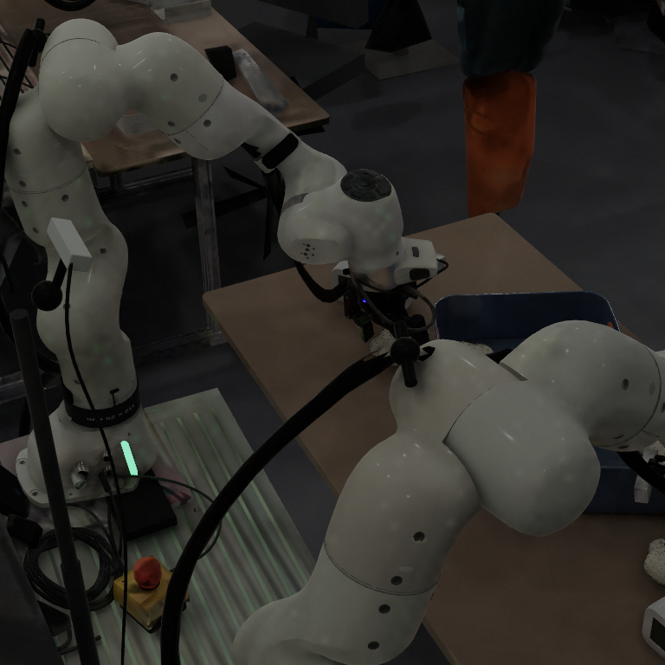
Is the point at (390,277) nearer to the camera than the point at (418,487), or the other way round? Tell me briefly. Looks like the point at (418,487).
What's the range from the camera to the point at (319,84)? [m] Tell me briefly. It's about 3.61 meters away.
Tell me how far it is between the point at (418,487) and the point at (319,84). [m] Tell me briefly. Around 2.71 meters.
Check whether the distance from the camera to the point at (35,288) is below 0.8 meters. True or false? false
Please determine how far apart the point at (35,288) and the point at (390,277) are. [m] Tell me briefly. They're about 0.67 meters apart.
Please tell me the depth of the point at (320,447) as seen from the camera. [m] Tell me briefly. Around 1.81 meters.
